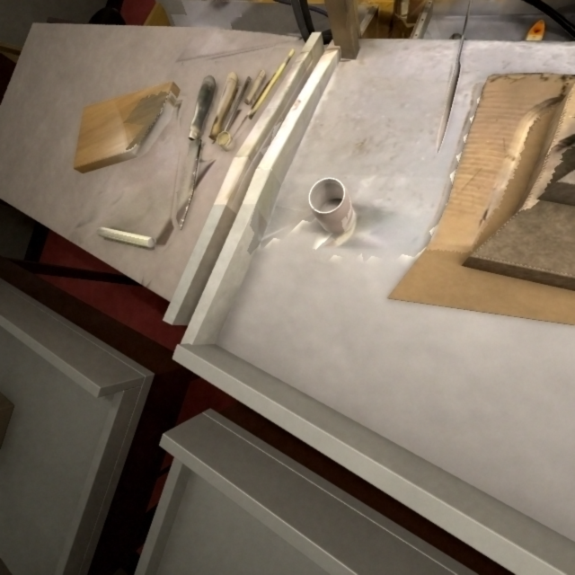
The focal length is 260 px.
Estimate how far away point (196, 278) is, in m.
0.441
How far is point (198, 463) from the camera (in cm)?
36.1
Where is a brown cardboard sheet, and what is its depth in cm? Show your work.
Position in the image: (519, 137)
Edge pixels: (481, 311), (515, 72)
Apparent size = √((515 - 481)² + (311 - 72)²) = 241 px
True size ≈ 32.0 cm
Distance = focal length · true size / apparent size = 260 · 32.0 / 241 = 34.5 cm
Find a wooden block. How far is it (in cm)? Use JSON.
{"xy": [125, 126], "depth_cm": 58.8}
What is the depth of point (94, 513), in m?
0.520
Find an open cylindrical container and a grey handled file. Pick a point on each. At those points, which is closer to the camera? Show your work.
Open cylindrical container: at (331, 198), depth ≈ 40.3 cm
Grey handled file: at (194, 156), depth ≈ 52.8 cm
Comparison: 40.3 < 52.8
Closer to the camera: open cylindrical container
